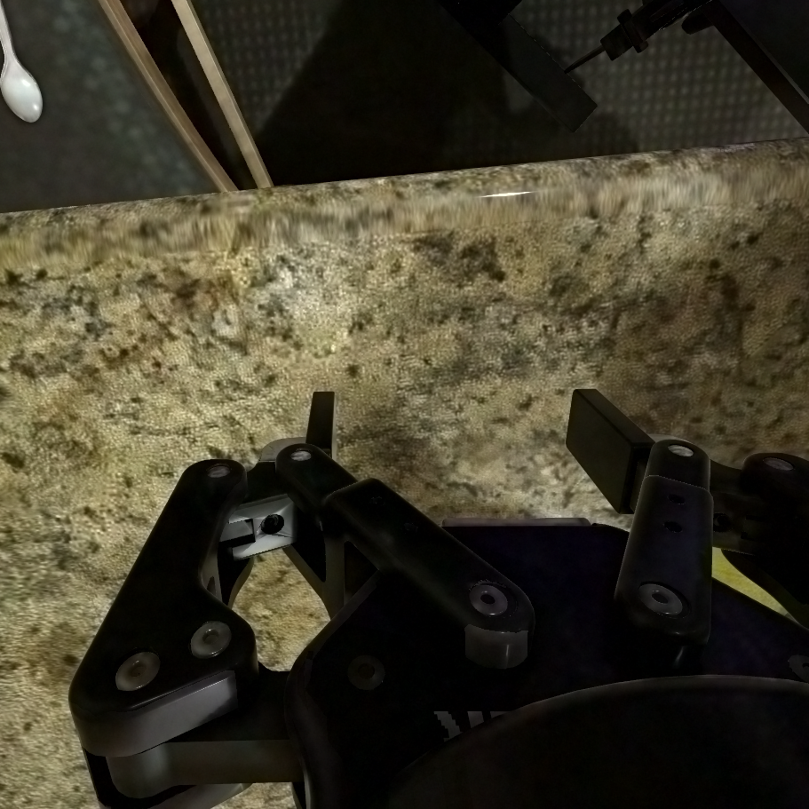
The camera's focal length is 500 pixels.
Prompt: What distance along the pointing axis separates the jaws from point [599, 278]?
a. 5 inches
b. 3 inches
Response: b.

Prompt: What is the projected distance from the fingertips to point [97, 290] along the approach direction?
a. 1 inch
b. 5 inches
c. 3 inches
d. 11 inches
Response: c.

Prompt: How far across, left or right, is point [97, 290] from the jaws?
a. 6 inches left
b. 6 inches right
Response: a.

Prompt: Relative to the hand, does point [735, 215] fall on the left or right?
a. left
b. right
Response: b.

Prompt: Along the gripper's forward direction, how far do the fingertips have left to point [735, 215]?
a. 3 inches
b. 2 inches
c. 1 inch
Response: a.

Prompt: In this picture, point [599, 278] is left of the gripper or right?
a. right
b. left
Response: a.

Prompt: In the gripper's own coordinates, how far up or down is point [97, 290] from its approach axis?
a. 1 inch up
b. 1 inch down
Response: a.

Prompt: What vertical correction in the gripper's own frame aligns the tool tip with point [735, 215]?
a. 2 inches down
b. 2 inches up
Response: b.

